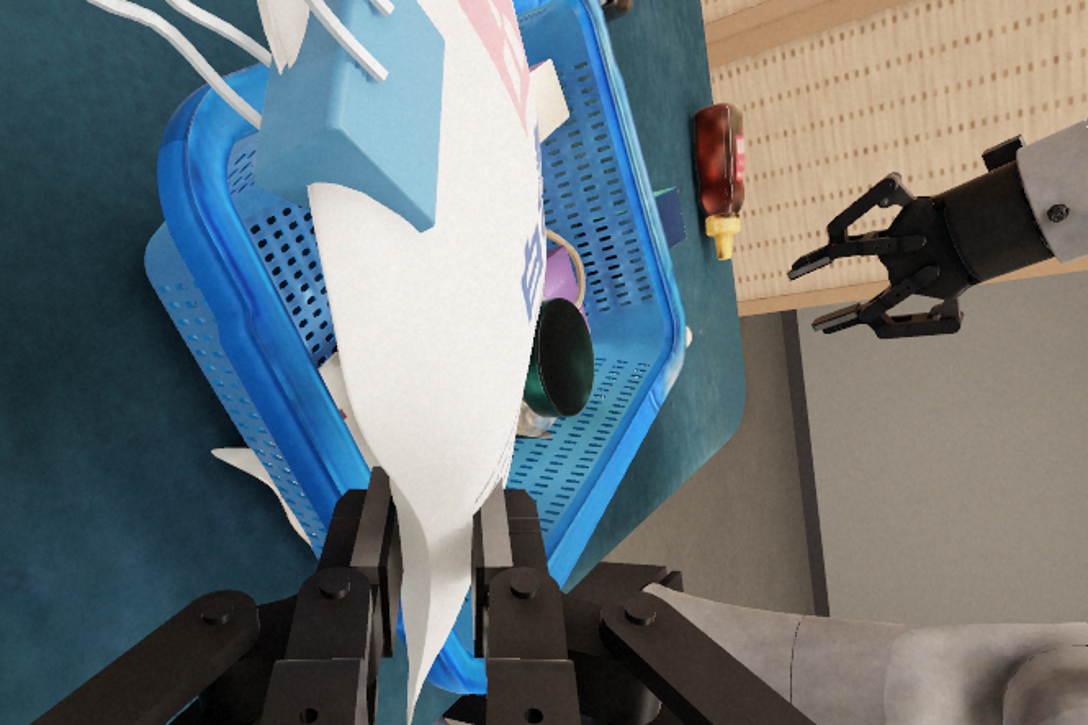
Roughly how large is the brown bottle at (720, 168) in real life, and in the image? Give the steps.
Actual size ≈ 12.4 cm
Opposite edges: (717, 103), (723, 212)
Size in pixels = √((723 - 717)² + (212 - 103)²) = 109 px
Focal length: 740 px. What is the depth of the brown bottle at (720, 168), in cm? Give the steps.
Distance from the camera = focal length · actual size / size in pixels = 740 · 12.4 / 109 = 84.2 cm
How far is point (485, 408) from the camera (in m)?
0.112
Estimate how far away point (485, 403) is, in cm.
11.1
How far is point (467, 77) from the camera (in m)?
0.111
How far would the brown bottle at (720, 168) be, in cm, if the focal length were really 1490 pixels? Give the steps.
Distance from the camera = focal length · actual size / size in pixels = 1490 · 12.4 / 109 = 169.5 cm
